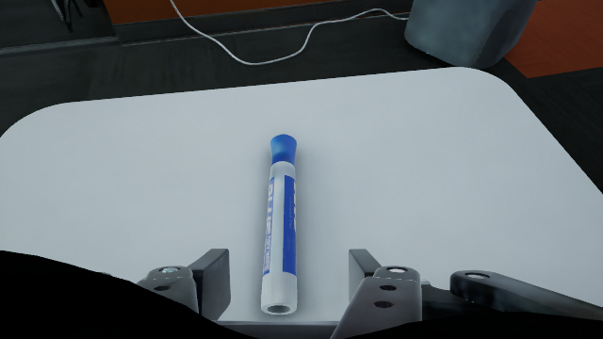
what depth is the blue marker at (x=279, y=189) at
21.2 cm
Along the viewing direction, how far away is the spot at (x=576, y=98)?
130.4 cm
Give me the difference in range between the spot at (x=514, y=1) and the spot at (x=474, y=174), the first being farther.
92.9 cm
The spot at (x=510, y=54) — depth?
149.7 cm
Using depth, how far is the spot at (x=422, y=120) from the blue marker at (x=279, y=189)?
14.0 cm
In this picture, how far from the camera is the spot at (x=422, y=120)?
28.0 cm
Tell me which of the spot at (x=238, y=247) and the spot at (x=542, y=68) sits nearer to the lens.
the spot at (x=238, y=247)
